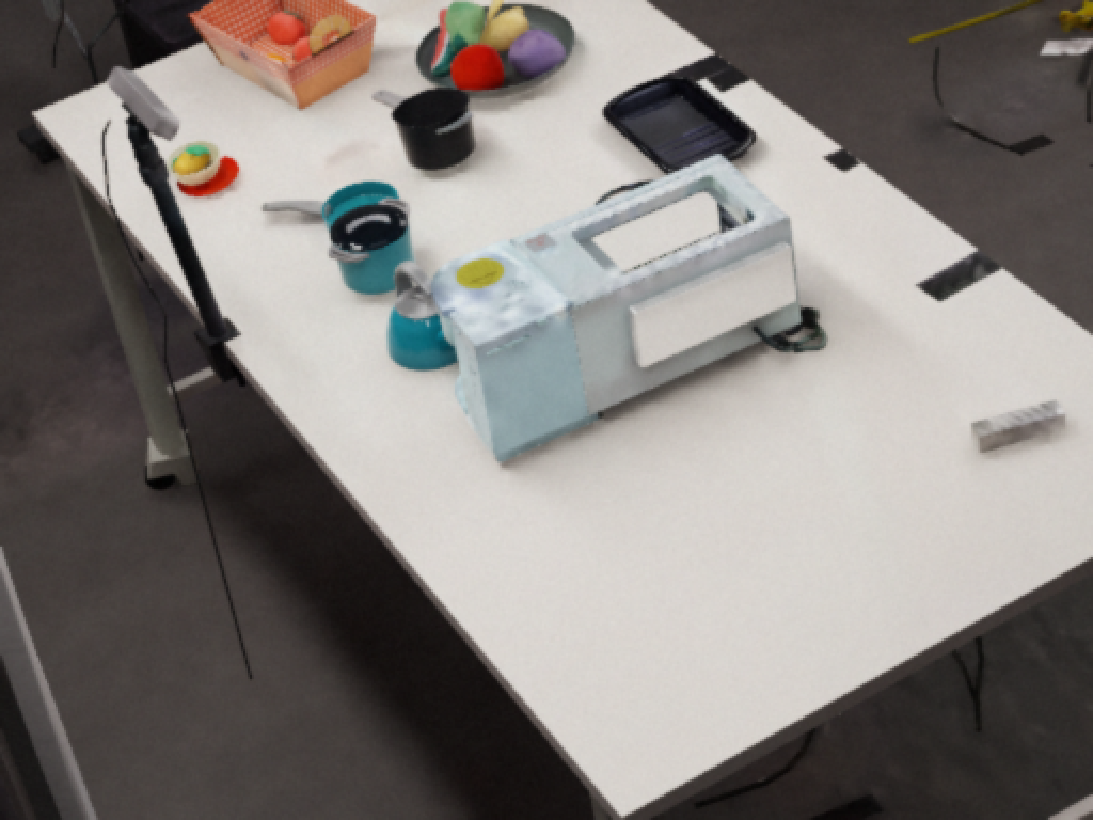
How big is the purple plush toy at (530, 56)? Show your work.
Actual size ≈ 7.7 cm
Edge pixels: (516, 71), (552, 35)
Size in pixels = sqrt((552 - 516)^2 + (71 - 35)^2) = 51 px
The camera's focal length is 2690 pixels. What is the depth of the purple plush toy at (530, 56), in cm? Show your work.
Depth = focal length * actual size / size in pixels = 2690 * 7.7 / 51 = 406.1 cm
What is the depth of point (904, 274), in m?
3.616
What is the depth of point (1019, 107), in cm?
521.0
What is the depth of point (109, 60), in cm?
588.0
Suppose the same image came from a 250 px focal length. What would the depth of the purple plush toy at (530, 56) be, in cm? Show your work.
Depth = focal length * actual size / size in pixels = 250 * 7.7 / 51 = 37.7 cm
